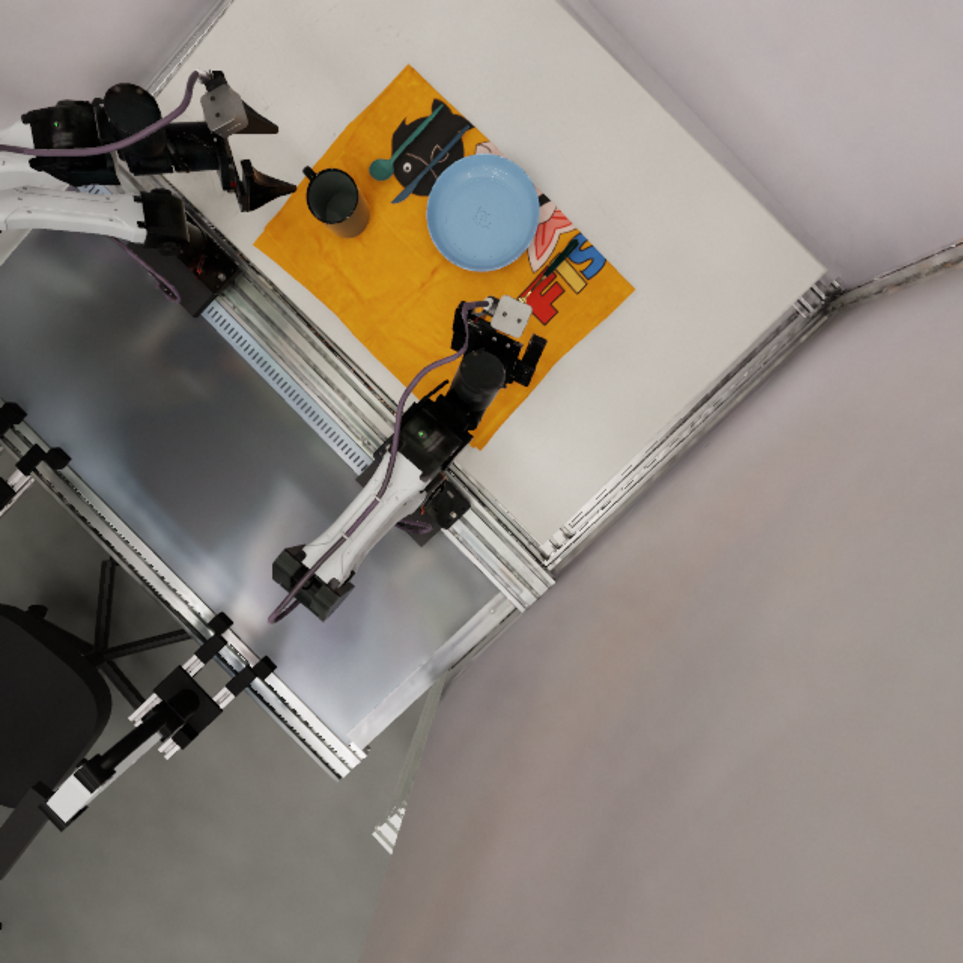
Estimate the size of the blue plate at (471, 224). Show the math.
Actual span ≈ 20.0 cm
Edge pixels: (441, 254), (523, 171)
Span in pixels = sqrt((523 - 441)^2 + (254 - 171)^2) = 117 px
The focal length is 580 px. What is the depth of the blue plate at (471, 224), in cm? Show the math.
Depth = focal length * actual span / span in pixels = 580 * 20.0 / 117 = 99.1 cm
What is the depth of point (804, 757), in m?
0.339
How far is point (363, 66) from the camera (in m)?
1.037
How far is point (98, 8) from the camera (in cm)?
95.6
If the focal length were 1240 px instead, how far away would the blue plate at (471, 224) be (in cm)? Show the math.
Depth = focal length * actual span / span in pixels = 1240 * 20.0 / 117 = 212.0 cm
